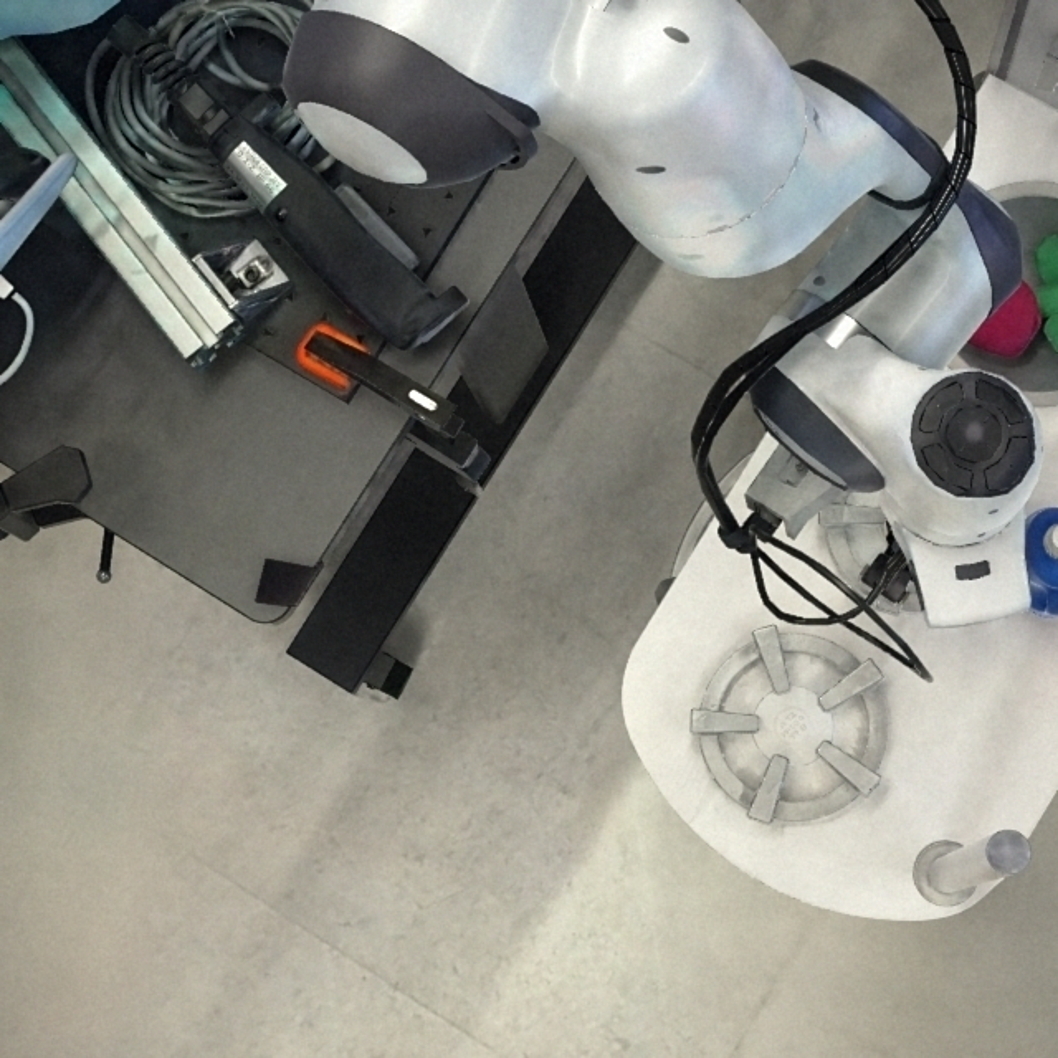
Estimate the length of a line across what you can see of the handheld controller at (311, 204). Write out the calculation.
Physical size ~ 26.4 cm
Edge pixels: (128, 15), (436, 333)
Size in the image = sqrt((436 - 128)**2 + (333 - 15)**2) = 443 px
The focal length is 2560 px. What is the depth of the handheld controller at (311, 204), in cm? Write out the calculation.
Distance from the camera = focal length * physical size / size in the image = 2560 * 26.4 / 443 = 152.6 cm
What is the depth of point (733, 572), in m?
1.811
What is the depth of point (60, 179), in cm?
143.5
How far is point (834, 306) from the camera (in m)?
1.381
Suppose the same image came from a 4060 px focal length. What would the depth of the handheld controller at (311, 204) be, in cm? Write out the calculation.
Distance from the camera = focal length * physical size / size in the image = 4060 * 26.4 / 443 = 242.0 cm
